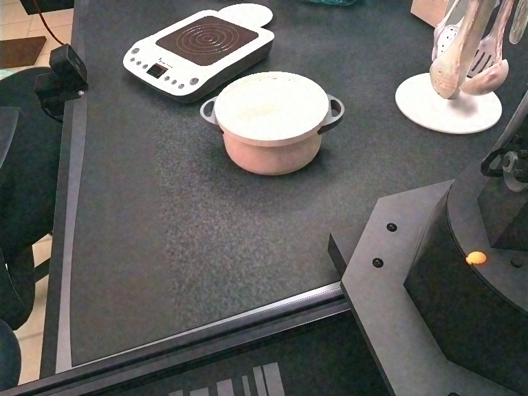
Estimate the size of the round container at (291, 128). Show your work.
True span ≈ 12.4 cm
Edges: (228, 154), (318, 85)
Apparent span = √((318 − 228)² + (154 − 85)²) = 113 px
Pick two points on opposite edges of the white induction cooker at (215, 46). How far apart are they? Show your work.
True span ≈ 18.6 cm
Edges: (143, 82), (258, 26)
Apparent span = √((258 − 143)² + (82 − 26)²) = 128 px
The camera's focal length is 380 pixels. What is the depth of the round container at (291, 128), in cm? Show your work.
Depth = focal length × true span / apparent span = 380 × 12.4 / 113 = 41.7 cm
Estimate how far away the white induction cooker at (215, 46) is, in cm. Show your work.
Depth = focal length × true span / apparent span = 380 × 18.6 / 128 = 55.2 cm
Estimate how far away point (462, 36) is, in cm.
38.3
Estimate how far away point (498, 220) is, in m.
0.188
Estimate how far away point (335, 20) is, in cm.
62.8
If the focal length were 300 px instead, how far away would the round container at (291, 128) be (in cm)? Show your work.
Depth = focal length × true span / apparent span = 300 × 12.4 / 113 = 32.9 cm
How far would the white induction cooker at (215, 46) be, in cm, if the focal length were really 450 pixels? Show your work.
Depth = focal length × true span / apparent span = 450 × 18.6 / 128 = 65.4 cm
